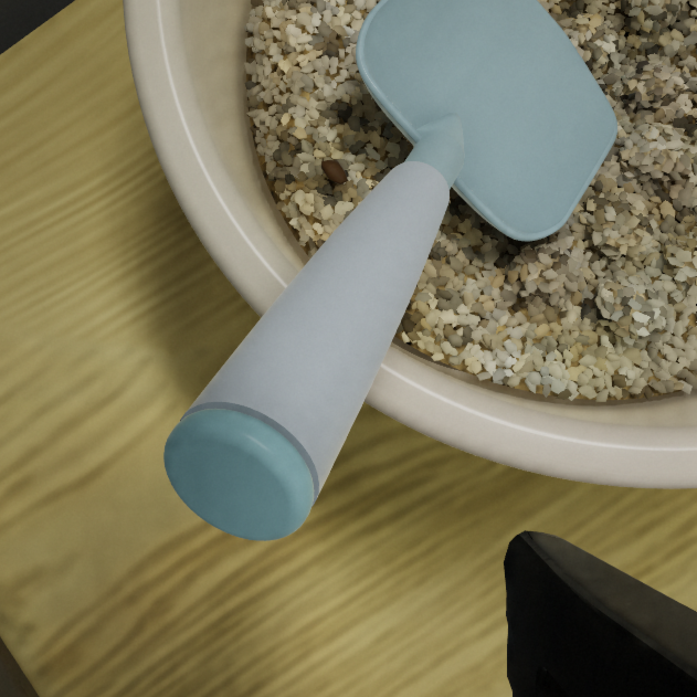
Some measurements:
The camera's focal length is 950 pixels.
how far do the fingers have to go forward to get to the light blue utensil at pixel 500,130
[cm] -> ~17.1 centimeters.
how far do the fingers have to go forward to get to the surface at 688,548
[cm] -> ~21.4 centimeters.
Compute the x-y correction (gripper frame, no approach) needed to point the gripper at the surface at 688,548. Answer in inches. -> Right: 6.3 inches / down: 5.6 inches.
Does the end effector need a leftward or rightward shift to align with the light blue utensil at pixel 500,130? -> Right.
